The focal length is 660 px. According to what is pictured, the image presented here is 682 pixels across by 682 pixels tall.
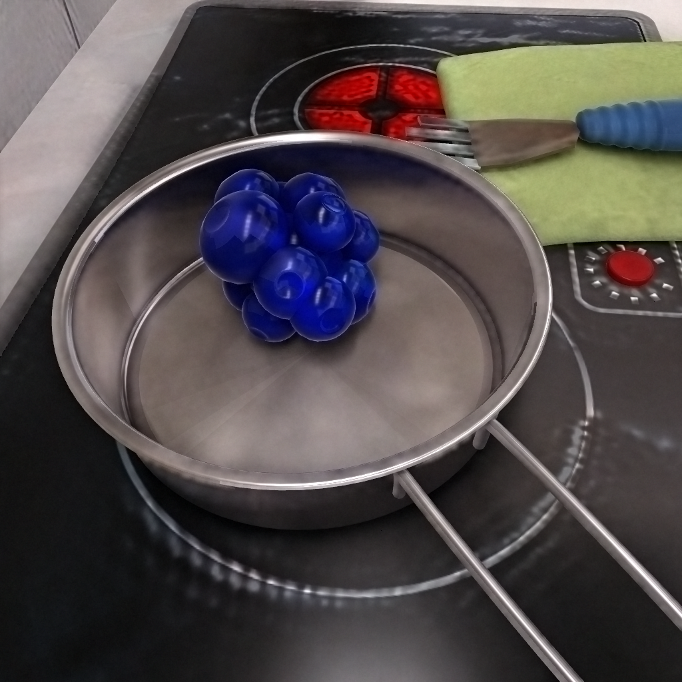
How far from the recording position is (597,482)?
0.136 metres

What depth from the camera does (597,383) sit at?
152 mm

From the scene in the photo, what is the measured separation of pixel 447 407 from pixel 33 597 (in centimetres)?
9.0

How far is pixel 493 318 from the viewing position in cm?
16.0

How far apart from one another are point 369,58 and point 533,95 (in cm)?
6.7

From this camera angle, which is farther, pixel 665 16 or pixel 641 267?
pixel 665 16

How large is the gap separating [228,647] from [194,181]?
0.350 ft

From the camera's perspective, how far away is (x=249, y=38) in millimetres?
265

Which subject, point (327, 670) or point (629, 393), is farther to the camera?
point (629, 393)

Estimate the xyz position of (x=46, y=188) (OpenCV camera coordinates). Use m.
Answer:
(-0.094, -0.049, 0.211)

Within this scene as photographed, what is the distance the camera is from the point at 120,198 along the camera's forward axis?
15.3 cm

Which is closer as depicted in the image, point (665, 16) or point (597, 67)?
point (597, 67)

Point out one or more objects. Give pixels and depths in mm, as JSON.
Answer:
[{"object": "fork", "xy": [615, 128], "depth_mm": 193}, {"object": "silver pot", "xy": [222, 450], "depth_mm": 141}]

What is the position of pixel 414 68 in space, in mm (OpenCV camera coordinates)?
(28, -102, 247)

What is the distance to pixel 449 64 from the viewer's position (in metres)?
0.242

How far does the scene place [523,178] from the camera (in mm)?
194

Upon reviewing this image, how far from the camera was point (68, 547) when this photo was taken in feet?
0.425
